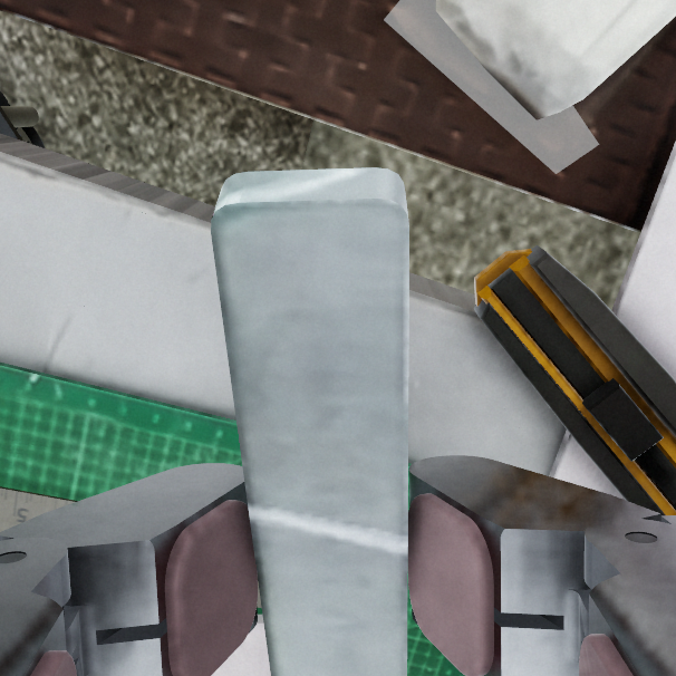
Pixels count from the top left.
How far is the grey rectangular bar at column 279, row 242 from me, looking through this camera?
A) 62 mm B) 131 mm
B) 131 mm
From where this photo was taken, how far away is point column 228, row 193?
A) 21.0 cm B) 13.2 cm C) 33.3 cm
B) 13.2 cm
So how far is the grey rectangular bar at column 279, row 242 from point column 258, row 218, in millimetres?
5 mm
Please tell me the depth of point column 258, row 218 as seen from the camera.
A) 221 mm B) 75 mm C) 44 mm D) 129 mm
D) 129 mm
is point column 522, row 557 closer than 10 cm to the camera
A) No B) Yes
A) No
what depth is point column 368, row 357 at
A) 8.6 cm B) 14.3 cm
B) 14.3 cm
